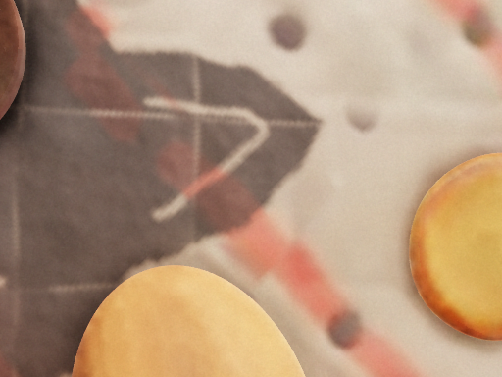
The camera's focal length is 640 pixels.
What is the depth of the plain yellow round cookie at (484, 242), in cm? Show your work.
Actual size ≈ 4.1 cm
Opposite edges: (484, 155), (484, 339)
Size in the image = 339 - 155 = 184 px
Depth = focal length × actual size / size in the image = 640 × 4.1 / 184 = 14.3 cm
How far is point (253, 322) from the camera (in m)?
0.105
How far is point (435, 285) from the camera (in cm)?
13.8
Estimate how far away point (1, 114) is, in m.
0.130
